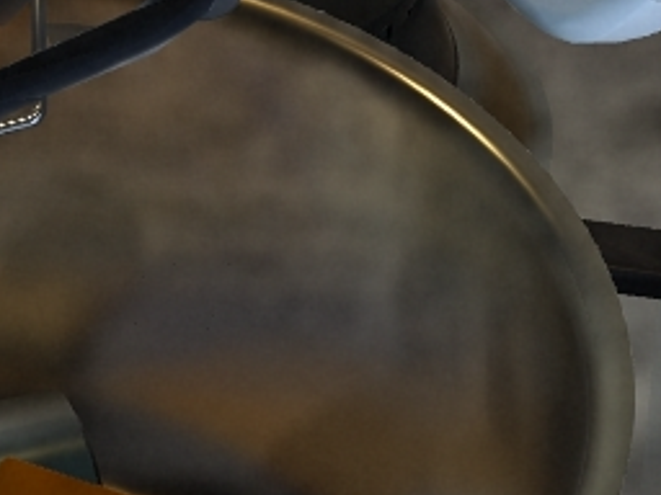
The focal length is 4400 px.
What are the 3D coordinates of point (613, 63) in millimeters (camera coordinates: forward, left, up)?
(931, -60, 39)

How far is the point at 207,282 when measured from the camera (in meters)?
0.680

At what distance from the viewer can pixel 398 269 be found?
65.4cm

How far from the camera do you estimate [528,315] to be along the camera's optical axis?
2.051 feet

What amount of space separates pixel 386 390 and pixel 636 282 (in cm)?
11.0

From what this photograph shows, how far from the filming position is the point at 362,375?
0.672m

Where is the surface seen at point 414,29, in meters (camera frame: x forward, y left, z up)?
(0.875, -0.017, 0.043)

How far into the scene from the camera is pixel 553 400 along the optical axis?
619 mm

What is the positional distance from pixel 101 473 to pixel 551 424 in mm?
108

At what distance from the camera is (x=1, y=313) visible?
692 millimetres

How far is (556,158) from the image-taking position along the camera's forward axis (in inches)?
35.69

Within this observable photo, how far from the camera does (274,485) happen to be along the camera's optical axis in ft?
2.290

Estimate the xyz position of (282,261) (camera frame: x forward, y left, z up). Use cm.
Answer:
(67.0, 0.7, -0.2)

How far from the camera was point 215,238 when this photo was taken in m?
0.674

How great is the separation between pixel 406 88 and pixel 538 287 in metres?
0.038

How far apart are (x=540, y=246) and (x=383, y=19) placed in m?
0.249
